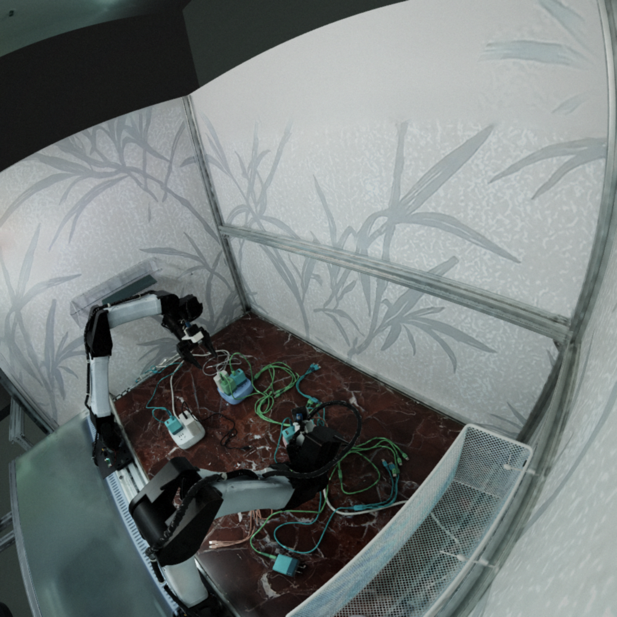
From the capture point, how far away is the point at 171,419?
821mm

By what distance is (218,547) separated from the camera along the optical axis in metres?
0.563

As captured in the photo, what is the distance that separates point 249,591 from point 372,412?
1.864ft

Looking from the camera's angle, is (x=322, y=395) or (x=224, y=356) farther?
(x=224, y=356)

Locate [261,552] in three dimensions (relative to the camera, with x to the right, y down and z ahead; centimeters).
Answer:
(-10.3, 52.9, 53.9)

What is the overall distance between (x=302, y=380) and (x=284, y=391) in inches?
2.79

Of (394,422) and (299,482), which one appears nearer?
(299,482)

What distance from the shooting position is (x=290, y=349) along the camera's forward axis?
1.121 m

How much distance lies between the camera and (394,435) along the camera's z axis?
758 millimetres

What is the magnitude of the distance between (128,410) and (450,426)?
3.472 feet

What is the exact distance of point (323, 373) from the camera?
0.995 meters

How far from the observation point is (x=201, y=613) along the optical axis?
0.356m

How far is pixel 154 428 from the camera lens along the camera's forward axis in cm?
90.3

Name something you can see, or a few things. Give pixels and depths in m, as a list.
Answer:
- teal cable (384,463): 0.689 m
- green cable (403,454): 0.702 m
- green cables (257,375): 1.031 m

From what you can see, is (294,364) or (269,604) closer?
(269,604)

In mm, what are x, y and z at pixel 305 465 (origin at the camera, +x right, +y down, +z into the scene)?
(-5, 287, 529)

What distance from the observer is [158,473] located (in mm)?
343

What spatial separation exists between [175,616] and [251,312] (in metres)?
1.168
